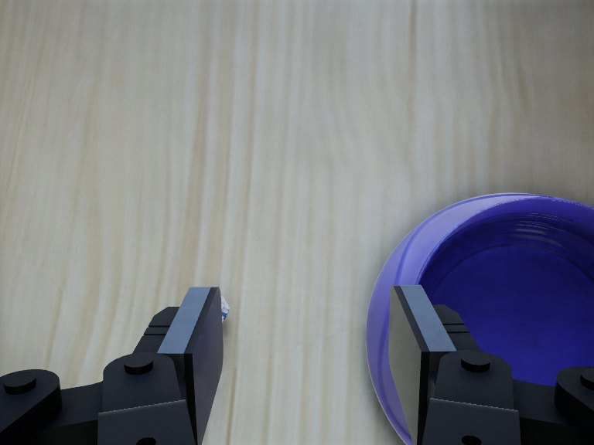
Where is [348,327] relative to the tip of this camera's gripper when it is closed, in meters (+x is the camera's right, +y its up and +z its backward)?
(0.016, -0.011, -0.075)

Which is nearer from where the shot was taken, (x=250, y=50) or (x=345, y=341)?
(x=345, y=341)

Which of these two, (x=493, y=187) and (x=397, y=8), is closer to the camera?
(x=493, y=187)

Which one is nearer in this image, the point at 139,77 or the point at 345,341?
the point at 345,341

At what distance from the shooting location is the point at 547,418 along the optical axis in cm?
10.4

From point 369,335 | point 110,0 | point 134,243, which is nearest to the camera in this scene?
point 369,335

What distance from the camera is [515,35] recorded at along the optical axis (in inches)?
9.92

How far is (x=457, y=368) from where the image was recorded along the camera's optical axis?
110 mm

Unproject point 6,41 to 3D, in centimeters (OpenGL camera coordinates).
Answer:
(-11.9, 7.4, -26.3)

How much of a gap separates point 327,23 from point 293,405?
0.15 metres

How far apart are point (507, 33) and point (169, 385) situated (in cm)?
20.7

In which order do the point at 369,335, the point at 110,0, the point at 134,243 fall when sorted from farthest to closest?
the point at 110,0 → the point at 134,243 → the point at 369,335

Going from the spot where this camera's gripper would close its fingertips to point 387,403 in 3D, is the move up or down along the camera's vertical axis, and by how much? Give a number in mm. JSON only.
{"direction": "down", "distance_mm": 34}

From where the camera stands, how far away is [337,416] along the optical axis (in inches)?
8.64

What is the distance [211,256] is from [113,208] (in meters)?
0.04

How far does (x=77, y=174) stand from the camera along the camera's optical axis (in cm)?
24.6

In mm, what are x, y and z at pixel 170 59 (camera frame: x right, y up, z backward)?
(-51, 66, -257)

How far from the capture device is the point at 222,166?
24.4 centimetres

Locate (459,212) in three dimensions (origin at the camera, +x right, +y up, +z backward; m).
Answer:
(0.054, 0.003, -0.212)

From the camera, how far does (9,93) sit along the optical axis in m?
0.26

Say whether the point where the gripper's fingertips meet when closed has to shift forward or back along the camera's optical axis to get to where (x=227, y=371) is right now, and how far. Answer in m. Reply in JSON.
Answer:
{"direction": "forward", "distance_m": 0.073}

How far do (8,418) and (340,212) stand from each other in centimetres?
15.7

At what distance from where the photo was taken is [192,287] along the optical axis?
0.492 feet

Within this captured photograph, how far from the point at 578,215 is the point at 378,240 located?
0.07m

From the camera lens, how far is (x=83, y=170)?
0.810ft

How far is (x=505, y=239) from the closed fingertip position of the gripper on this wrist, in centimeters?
10.4

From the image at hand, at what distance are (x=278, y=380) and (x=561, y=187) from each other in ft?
0.41
